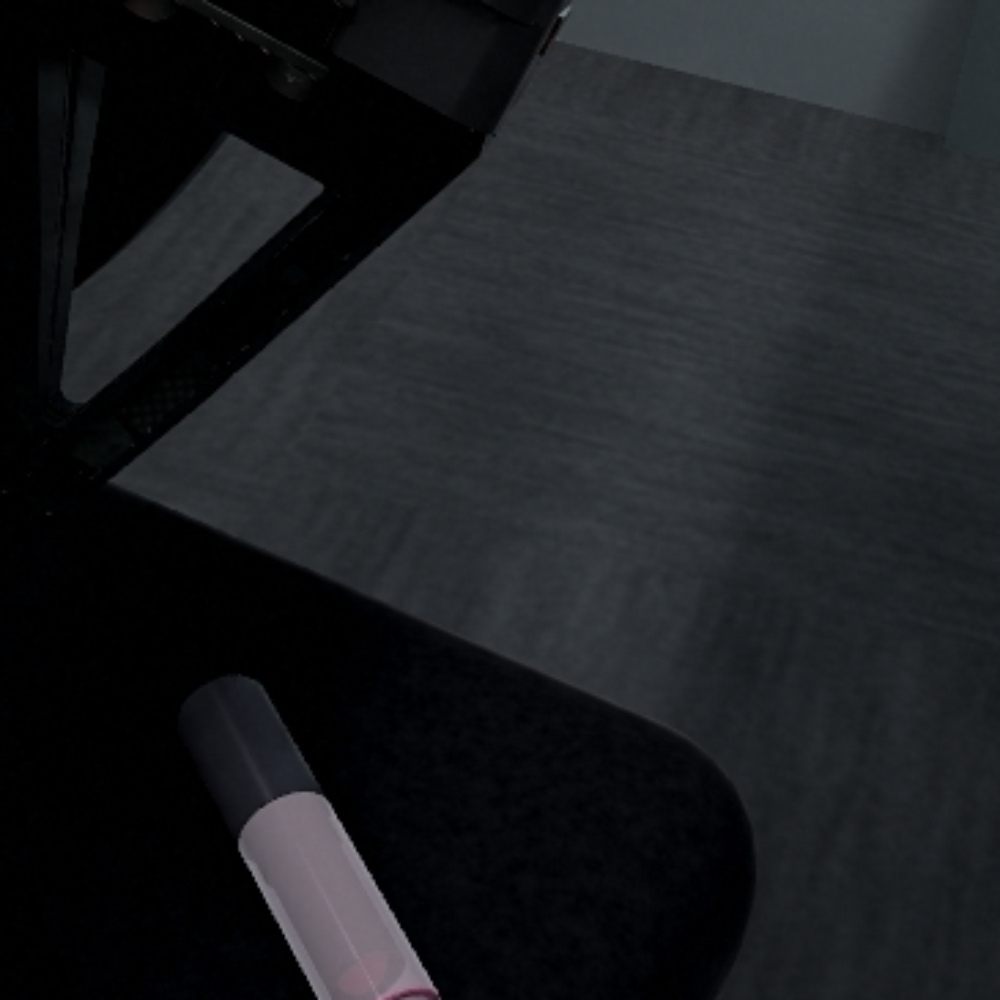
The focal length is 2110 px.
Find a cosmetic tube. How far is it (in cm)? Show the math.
Pixel: (341, 943)
Endpoints: (293, 950), (386, 901)
Size in pixels = sqrt((386 - 293)^2 + (950 - 901)^2) = 105 px
Real size ≈ 1.9 cm
Distance from the camera = focal length * real size / size in pixels = 2110 * 1.9 / 105 = 38.2 cm
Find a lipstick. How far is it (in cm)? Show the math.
Pixel: (223, 721)
Endpoints: (200, 774), (285, 728)
Size in pixels = sqrt((285 - 200)^2 + (774 - 728)^2) = 97 px
Real size ≈ 1.9 cm
Distance from the camera = focal length * real size / size in pixels = 2110 * 1.9 / 97 = 41.3 cm
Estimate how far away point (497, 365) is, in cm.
137.8
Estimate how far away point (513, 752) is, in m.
0.46
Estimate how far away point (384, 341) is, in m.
1.38
